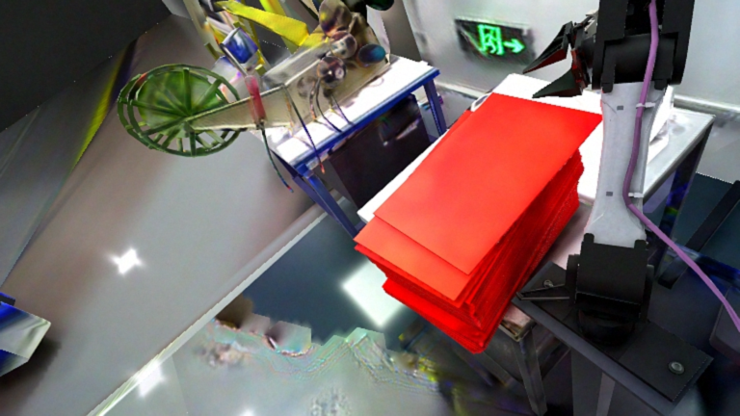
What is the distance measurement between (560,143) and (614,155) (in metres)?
0.190

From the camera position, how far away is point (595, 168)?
30.34 inches

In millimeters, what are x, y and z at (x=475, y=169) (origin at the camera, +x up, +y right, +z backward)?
(70, 190, -663)

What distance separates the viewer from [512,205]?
584 mm

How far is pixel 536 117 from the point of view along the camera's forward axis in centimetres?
68.3

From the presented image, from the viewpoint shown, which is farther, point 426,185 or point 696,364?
point 426,185

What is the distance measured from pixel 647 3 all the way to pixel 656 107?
0.404 ft

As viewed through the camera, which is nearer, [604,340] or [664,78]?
[664,78]

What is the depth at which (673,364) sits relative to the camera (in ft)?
1.486

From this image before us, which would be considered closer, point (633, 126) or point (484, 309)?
point (633, 126)

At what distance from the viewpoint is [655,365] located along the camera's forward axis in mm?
465

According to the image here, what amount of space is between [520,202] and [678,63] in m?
0.253

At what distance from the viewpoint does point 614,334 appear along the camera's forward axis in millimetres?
476

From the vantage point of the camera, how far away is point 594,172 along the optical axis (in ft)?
2.512

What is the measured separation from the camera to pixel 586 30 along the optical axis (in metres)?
0.704

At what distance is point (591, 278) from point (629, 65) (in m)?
0.258

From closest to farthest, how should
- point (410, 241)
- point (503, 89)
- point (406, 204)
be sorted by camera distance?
point (410, 241) < point (406, 204) < point (503, 89)

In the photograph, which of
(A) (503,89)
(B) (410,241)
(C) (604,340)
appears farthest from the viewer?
(A) (503,89)

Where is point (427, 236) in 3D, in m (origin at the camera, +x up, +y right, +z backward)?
(-0.047, 0.095, -0.612)

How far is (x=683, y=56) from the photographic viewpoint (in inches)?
16.08

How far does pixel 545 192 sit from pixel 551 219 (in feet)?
0.198

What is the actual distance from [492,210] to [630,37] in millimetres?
283

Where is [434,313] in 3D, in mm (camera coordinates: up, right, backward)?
(-187, 113, -652)
